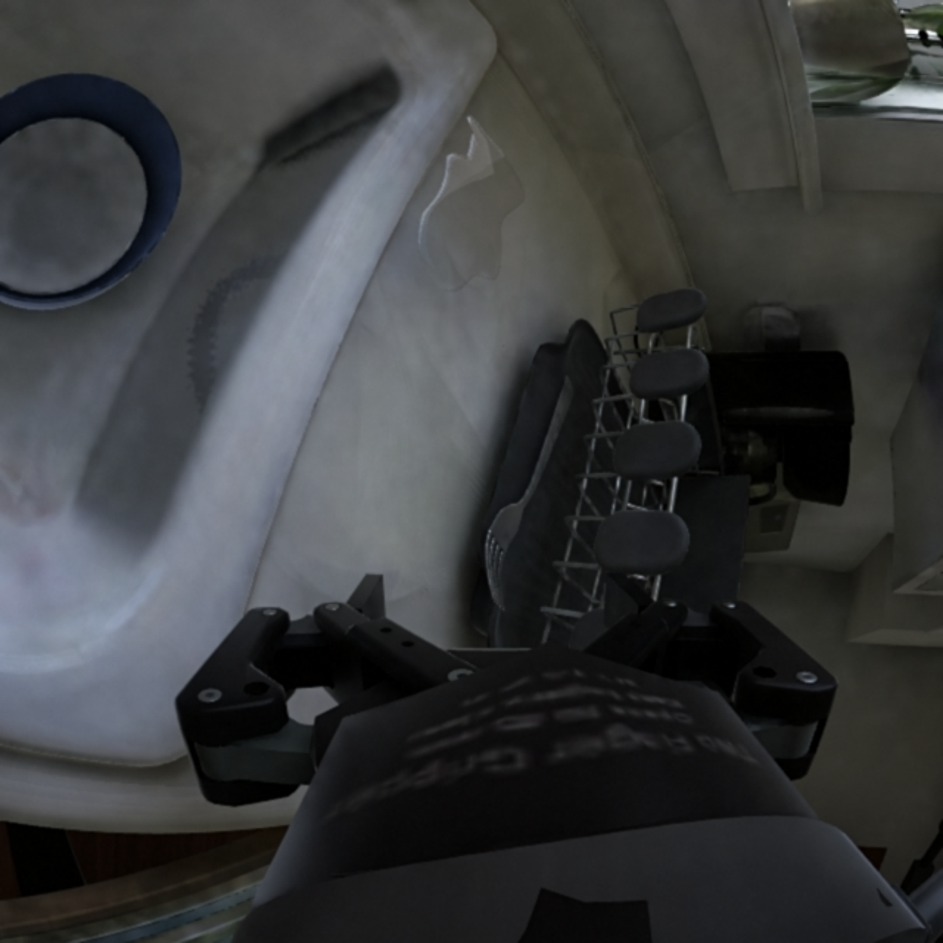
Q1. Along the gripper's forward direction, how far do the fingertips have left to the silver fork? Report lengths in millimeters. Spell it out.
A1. one hundred ten millimetres

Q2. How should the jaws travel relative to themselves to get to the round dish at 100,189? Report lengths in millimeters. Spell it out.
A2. two hundred eighty millimetres to the left / two hundred fifty-one millimetres up / fifty-six millimetres forward

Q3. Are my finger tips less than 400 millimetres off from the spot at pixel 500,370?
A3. yes

